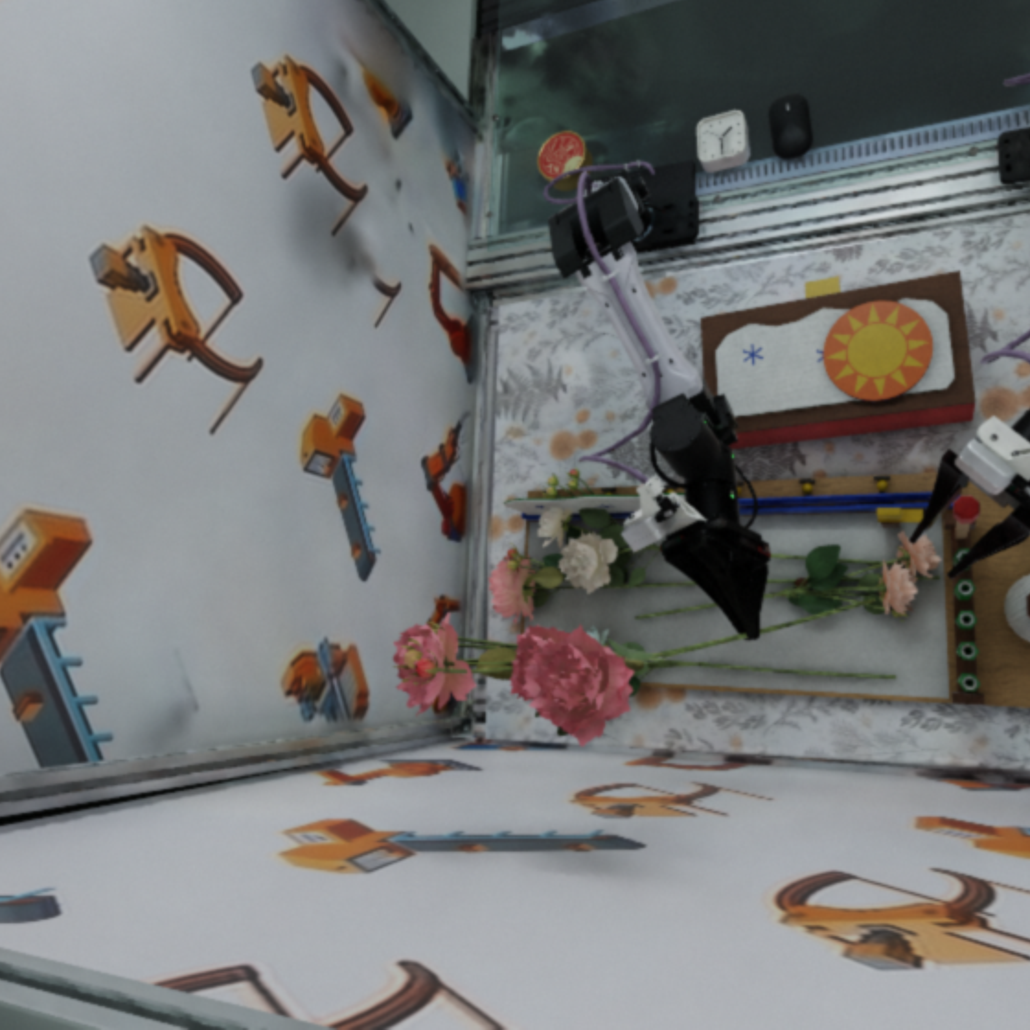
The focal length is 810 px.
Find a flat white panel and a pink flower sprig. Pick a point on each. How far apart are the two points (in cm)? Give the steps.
Flat white panel: at (784, 357), depth ≈ 106.3 cm
Pink flower sprig: at (572, 677), depth ≈ 55.9 cm
Difference across the image ≈ 40.6 cm
Depth difference = 106.3 - 55.9 = 50.4 cm
Distance = sqrt(difference across the image^2 + depth difference^2) = sqrt(40.6^2 + 50.4^2) = 64.7 cm
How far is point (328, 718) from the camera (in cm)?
103.8
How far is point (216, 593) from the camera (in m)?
0.883
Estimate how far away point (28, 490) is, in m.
0.703
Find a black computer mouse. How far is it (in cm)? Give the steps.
Location: (797, 142)
Opposite edges: (786, 95), (794, 157)
Span in pixels = sqrt((794 - 786)^2 + (157 - 95)^2) = 63 px
Physical span ≈ 9.5 cm
Distance = focal length * physical span / span in pixels = 810 * 9.5 / 63 = 122.1 cm
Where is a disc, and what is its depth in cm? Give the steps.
Location: (876, 339)
Opposite edges: (824, 351), (932, 351)
Span in pixels = 932 - 824 = 108 px
Physical span ≈ 12.8 cm
Distance = focal length * physical span / span in pixels = 810 * 12.8 / 108 = 96.0 cm
